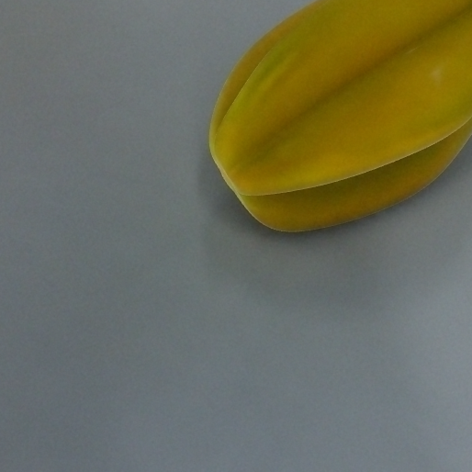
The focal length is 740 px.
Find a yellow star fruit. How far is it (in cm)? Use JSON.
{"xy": [377, 108], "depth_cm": 21.5}
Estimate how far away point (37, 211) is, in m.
0.279
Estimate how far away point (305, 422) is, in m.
0.205
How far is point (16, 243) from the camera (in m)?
0.270
